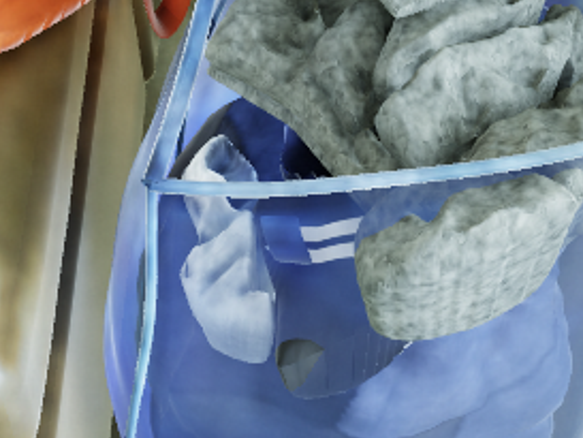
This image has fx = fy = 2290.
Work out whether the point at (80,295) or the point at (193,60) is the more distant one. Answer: the point at (80,295)
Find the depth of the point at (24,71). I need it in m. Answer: approximately 1.68 m
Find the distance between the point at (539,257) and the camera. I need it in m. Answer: approximately 1.43 m
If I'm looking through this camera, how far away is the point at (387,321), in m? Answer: approximately 1.44 m
